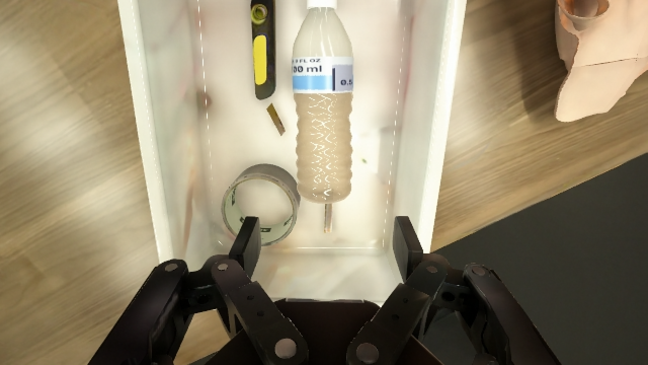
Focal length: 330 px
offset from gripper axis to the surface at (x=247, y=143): Left 9.0 centimetres; down 1.7 centimetres
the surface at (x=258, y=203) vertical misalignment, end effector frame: Down 9.1 centimetres
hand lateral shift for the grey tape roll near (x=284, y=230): Left 4.7 centimetres
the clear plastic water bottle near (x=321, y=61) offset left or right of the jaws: Left 0.3 centimetres
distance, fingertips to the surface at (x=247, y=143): 21.7 centimetres
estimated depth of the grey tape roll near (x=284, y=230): 37.5 centimetres
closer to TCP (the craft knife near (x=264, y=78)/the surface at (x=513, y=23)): The craft knife near (x=264, y=78)
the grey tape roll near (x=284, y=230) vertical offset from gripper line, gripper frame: Down 10.6 centimetres
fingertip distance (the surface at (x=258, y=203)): 22.5 centimetres
